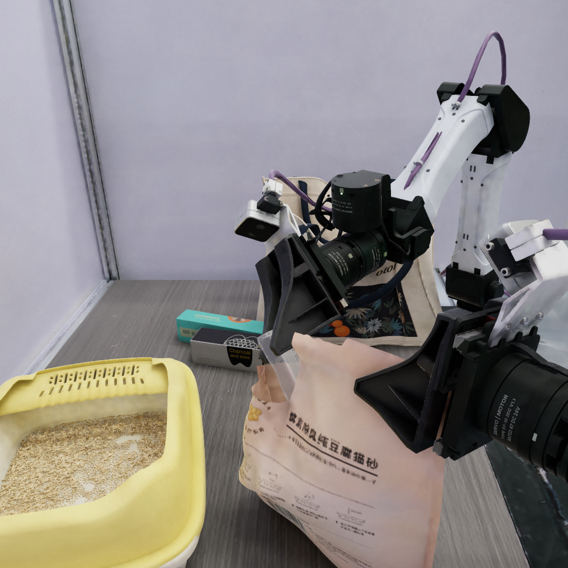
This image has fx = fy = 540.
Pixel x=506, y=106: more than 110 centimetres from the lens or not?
No.
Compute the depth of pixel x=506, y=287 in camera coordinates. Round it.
It's 33 centimetres away.
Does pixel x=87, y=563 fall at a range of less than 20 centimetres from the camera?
No.
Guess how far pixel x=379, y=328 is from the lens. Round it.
Looks like 97 centimetres.
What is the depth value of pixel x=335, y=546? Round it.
Somewhere near 52 centimetres.
